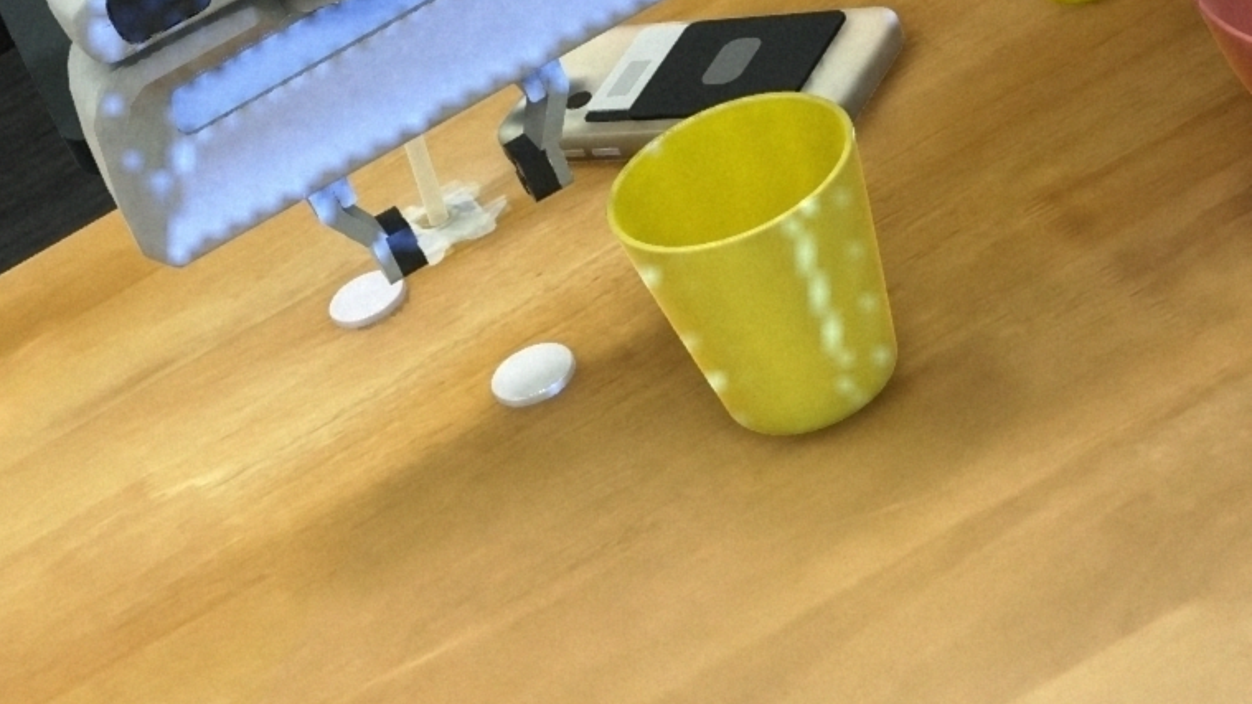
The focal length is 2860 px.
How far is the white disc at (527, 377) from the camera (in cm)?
95.3
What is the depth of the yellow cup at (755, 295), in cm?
88.3
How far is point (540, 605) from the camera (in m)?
0.87
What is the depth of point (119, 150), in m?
0.87
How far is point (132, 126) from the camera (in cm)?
86.8
